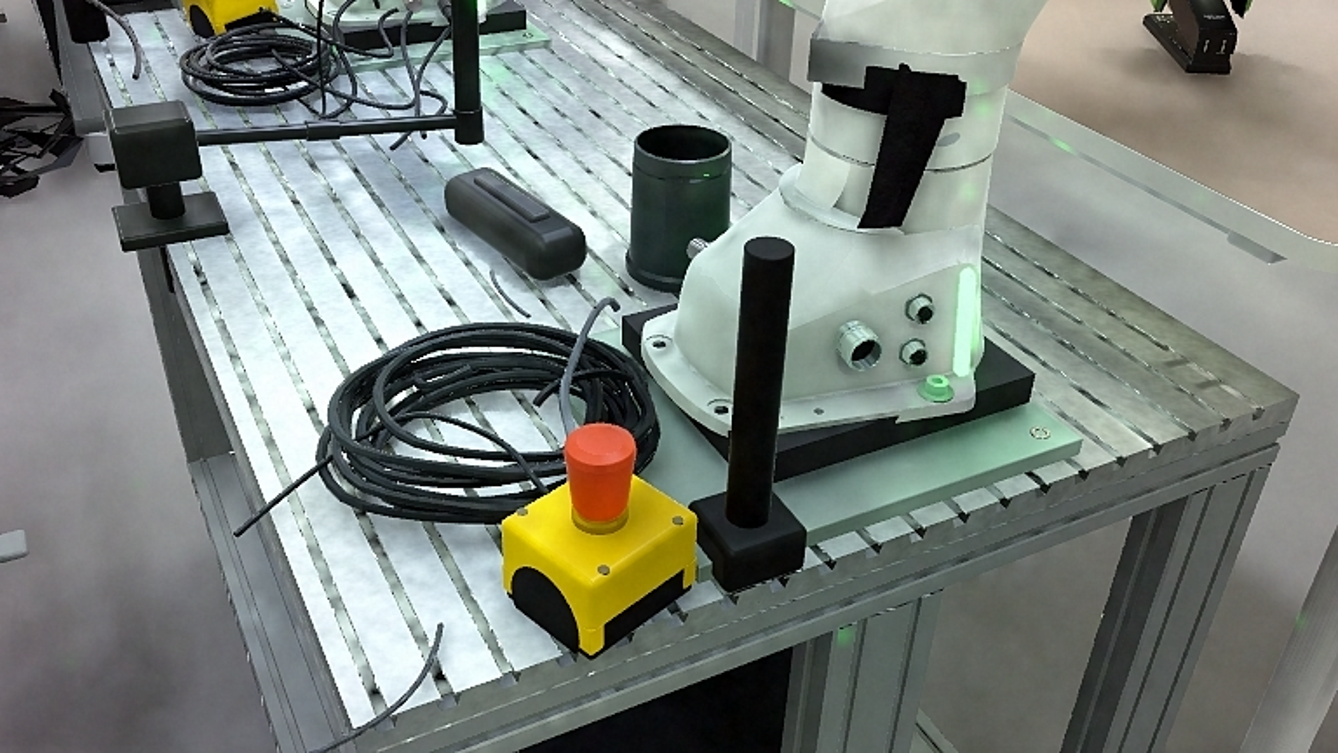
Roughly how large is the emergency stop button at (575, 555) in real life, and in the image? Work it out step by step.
True size: about 9.4 cm
Endpoints: (514, 606), (656, 489)
Size in pixels = sqrt((656 - 514)^2 + (606 - 489)^2) = 184 px
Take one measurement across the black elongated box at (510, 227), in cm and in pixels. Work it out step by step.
True size: about 5.2 cm
Endpoints: (494, 250), (534, 197)
Size in pixels = sqrt((534 - 494)^2 + (250 - 197)^2) = 66 px
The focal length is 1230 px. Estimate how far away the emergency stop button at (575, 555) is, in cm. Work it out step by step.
Depth = focal length * true size / size in pixels = 1230 * 9.4 / 184 = 62.8 cm
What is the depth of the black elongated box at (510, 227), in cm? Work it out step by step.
Depth = focal length * true size / size in pixels = 1230 * 5.2 / 66 = 96.9 cm
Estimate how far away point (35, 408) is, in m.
2.00
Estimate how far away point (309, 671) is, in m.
1.37
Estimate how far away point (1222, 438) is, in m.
0.80
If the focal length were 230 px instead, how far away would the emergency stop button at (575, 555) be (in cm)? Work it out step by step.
Depth = focal length * true size / size in pixels = 230 * 9.4 / 184 = 11.8 cm
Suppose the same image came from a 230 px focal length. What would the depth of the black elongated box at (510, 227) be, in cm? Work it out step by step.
Depth = focal length * true size / size in pixels = 230 * 5.2 / 66 = 18.1 cm
